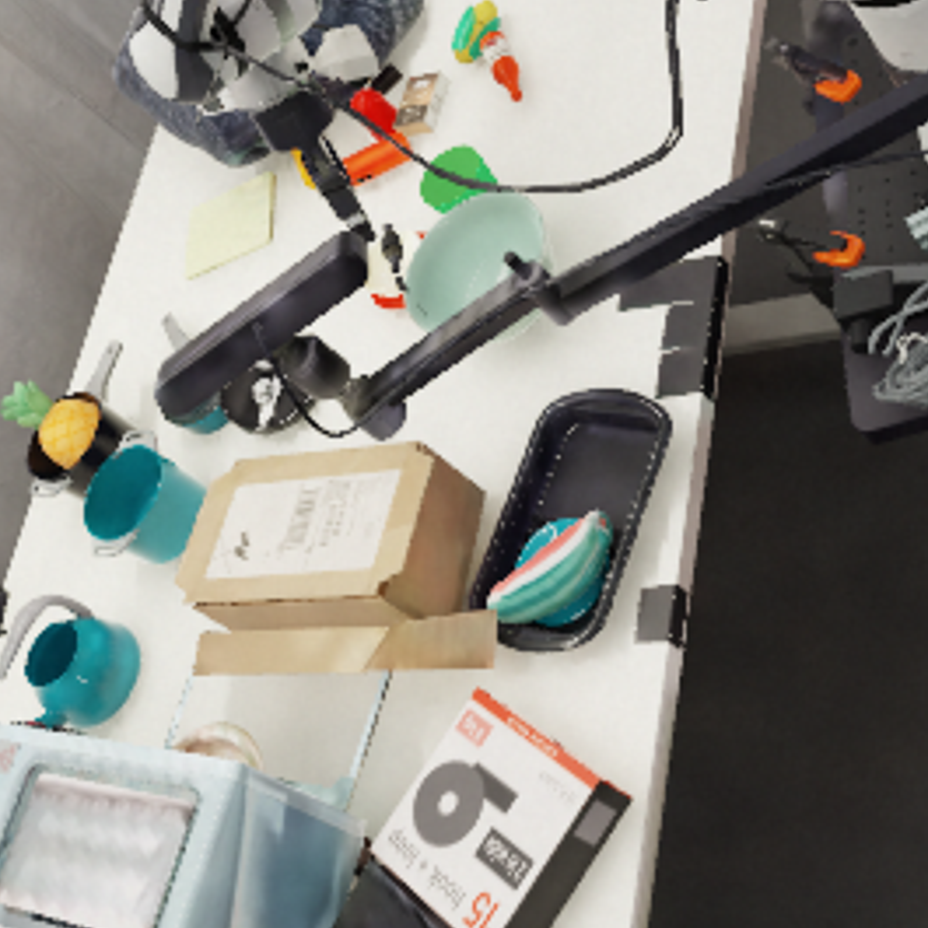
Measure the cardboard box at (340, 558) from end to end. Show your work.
Actual size ≈ 28.9 cm
Endpoints: (178, 566), (472, 553)
Apparent size = √((472 − 178)² + (566 − 553)²) = 294 px
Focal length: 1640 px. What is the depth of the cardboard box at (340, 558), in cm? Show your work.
Depth = focal length × actual size / apparent size = 1640 × 28.9 / 294 = 161.2 cm
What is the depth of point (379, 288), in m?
1.797
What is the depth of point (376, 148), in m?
1.893
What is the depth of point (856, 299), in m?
1.403
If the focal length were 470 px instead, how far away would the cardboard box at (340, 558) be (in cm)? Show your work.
Depth = focal length × actual size / apparent size = 470 × 28.9 / 294 = 46.2 cm
